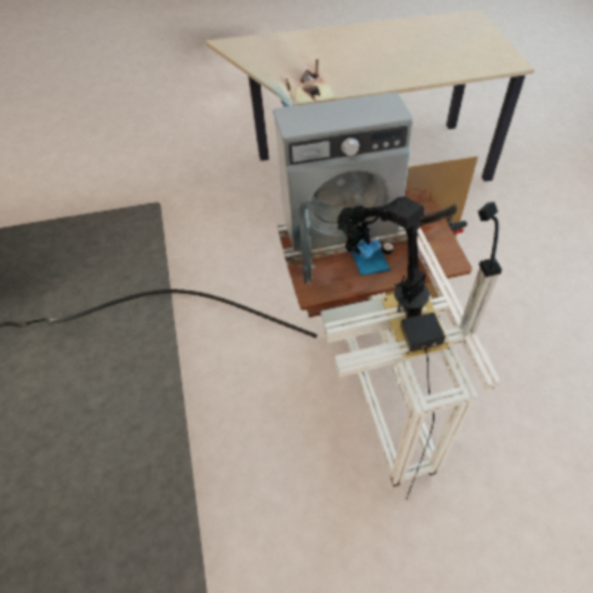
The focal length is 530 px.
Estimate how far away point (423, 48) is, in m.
2.624
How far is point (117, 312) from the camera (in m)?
2.445
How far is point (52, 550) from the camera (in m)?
1.840
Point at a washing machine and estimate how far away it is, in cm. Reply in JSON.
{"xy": [353, 144], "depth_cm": 142.1}
